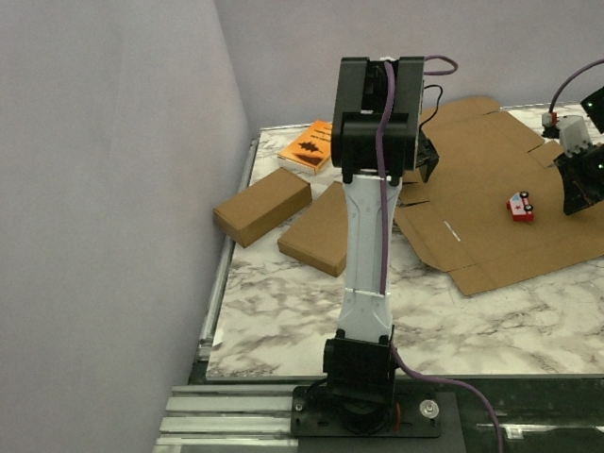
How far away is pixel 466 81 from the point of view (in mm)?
1107

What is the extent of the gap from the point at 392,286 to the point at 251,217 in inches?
11.76

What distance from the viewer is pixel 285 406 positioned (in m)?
0.643

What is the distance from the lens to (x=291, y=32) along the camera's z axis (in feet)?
3.435

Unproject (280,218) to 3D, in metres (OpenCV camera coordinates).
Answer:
(-0.043, -0.016, 0.911)

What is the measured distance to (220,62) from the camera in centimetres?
102.7

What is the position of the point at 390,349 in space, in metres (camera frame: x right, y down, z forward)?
(0.101, 0.141, 0.509)

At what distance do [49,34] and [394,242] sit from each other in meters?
0.622

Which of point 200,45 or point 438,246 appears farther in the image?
point 200,45

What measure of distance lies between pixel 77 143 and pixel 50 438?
313 millimetres

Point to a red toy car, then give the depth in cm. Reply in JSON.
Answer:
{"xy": [523, 211], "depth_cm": 82.0}

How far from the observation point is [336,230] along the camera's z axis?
83.9 cm

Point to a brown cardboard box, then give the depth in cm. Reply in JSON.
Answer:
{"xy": [264, 214], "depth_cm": 87.3}

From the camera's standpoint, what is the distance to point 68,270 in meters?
0.481

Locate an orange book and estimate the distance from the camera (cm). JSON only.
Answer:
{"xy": [309, 154], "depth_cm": 105.1}

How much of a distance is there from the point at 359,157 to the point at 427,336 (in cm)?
34.9

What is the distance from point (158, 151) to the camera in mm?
700

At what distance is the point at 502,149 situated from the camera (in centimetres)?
99.1

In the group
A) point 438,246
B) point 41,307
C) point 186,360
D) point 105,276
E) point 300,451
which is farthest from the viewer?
point 438,246

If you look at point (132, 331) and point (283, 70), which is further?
point (283, 70)
